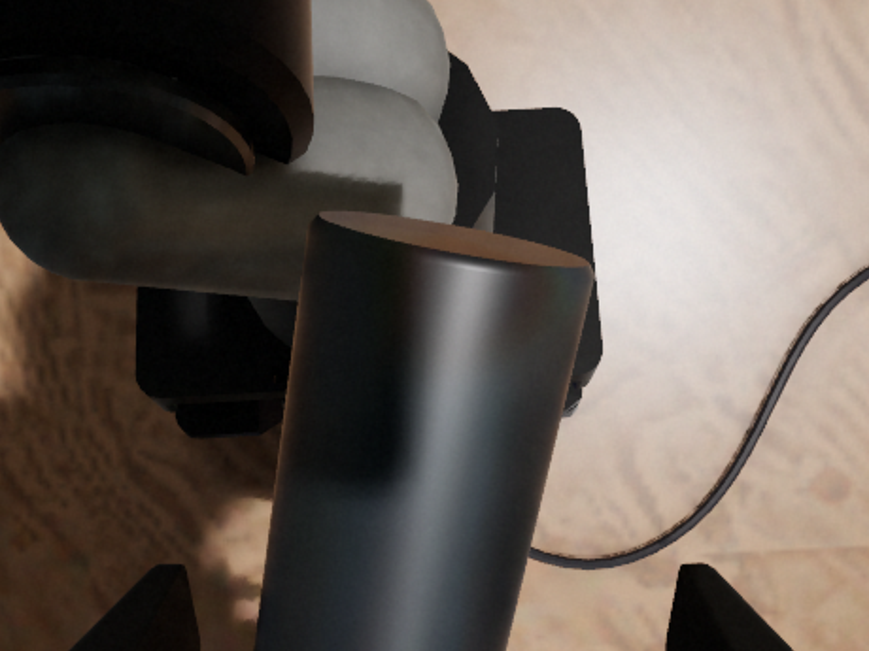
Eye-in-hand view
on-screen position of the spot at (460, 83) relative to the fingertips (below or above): above
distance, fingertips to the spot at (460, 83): 11.8 centimetres
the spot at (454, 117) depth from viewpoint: 20.0 centimetres
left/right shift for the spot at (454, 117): 0.3 centimetres right
